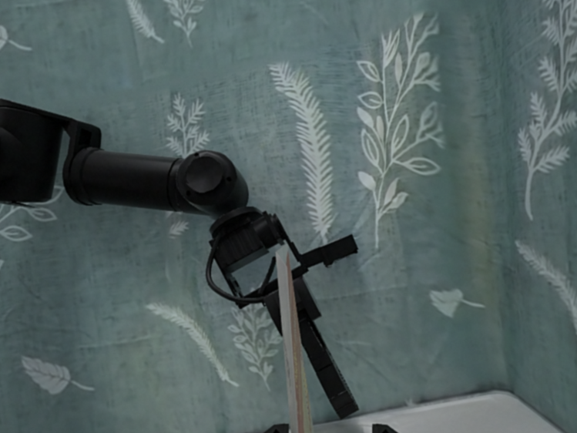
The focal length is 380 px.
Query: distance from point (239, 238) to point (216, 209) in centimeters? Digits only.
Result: 5.0
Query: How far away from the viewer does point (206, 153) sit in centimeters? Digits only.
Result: 49.2
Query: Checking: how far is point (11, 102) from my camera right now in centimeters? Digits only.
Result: 50.6
